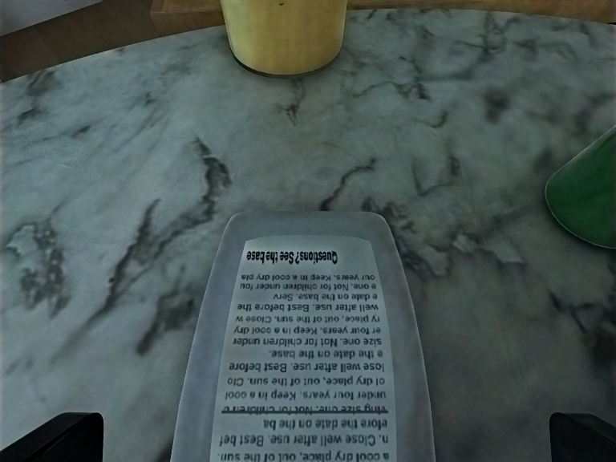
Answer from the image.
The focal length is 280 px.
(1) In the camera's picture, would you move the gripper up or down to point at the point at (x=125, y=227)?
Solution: Up
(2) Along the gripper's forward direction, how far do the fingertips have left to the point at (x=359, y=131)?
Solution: 9.5 cm
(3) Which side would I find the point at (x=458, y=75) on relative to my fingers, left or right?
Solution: Right
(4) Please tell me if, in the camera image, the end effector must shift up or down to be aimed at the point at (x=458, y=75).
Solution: Up
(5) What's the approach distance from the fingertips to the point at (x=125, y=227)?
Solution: 6.9 cm
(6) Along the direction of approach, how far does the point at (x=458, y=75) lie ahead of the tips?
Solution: 11.5 cm
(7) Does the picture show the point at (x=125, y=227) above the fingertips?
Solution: Yes
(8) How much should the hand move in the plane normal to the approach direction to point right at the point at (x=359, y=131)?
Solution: Right by 2.9 cm and up by 11.4 cm
